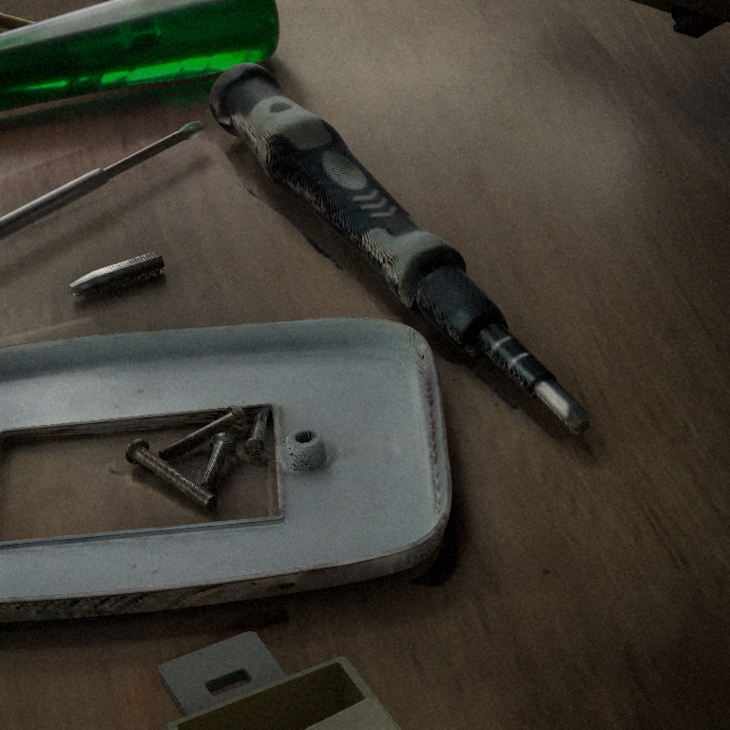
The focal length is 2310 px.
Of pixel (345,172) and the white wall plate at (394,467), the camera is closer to the white wall plate at (394,467).
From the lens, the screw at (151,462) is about 19.0 inches away.
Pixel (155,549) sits 18.1 inches from the camera.
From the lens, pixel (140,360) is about 20.3 inches away.
